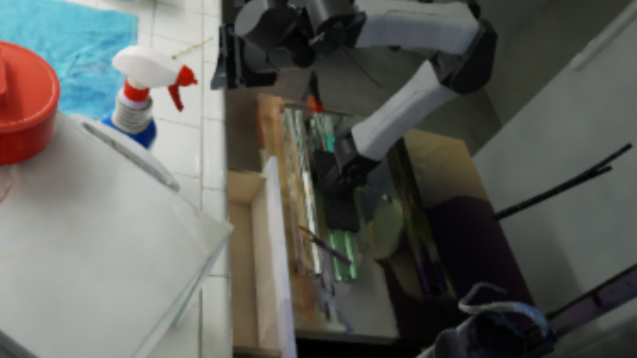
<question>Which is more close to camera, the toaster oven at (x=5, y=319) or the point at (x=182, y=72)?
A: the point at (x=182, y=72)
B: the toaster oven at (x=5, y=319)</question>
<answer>B</answer>
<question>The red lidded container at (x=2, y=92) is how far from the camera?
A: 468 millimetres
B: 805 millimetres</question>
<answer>A</answer>
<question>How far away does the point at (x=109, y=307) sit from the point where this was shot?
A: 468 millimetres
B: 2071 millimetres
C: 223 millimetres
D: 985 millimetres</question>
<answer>A</answer>
